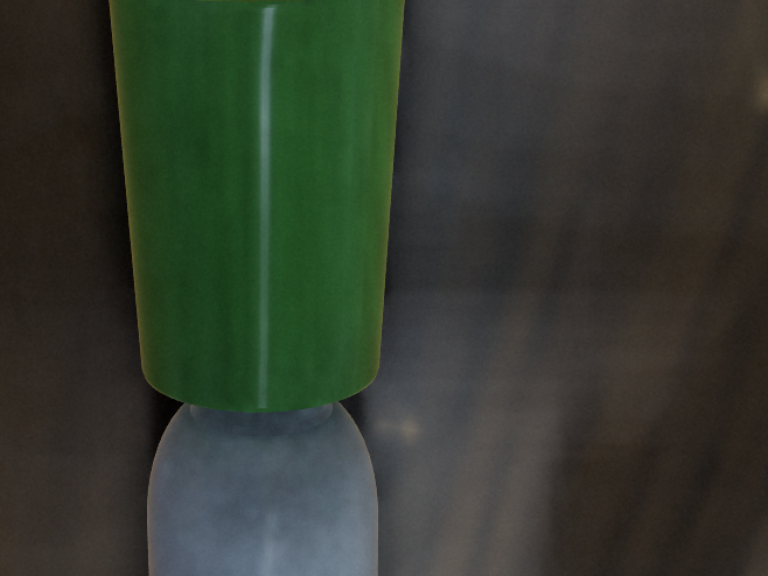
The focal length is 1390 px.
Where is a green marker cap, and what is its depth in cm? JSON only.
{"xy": [210, 170], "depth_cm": 7.8}
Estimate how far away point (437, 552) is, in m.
0.107
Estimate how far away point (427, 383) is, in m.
0.101
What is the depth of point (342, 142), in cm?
7.8
